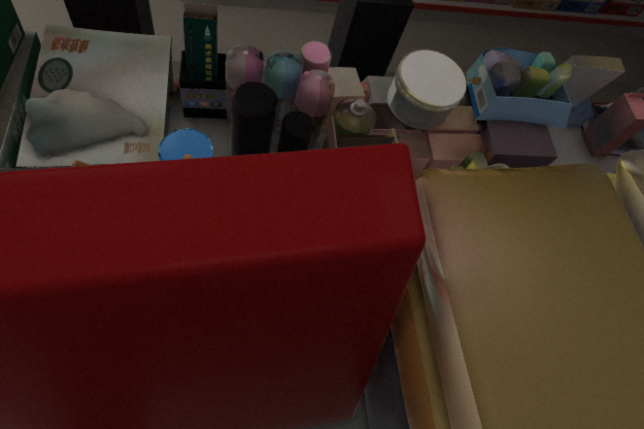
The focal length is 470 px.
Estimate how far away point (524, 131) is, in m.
0.84
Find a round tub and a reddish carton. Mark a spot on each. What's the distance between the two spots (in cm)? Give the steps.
Round tub: at (410, 118), depth: about 80.5 cm
Reddish carton: at (636, 113), depth: about 86.8 cm
Difference in the image plane: about 42.6 cm
Depth difference = 86.8 - 80.5 = 6.3 cm
Distance = sqrt(difference in the image plane^2 + depth difference^2) = sqrt(42.6^2 + 6.3^2) = 43.1 cm
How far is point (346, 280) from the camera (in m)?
0.40
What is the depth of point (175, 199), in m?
0.37
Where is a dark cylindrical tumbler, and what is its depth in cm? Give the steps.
Location: (256, 115)
Opposite edges: (231, 118), (274, 119)
Span in the image = sqrt((274 - 231)^2 + (119 - 118)^2) = 43 px
Actual span: about 6.0 cm
Depth = focal length * actual span / span in the image = 470 * 6.0 / 43 = 65.6 cm
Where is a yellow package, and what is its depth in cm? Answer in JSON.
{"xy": [558, 403], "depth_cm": 37.4}
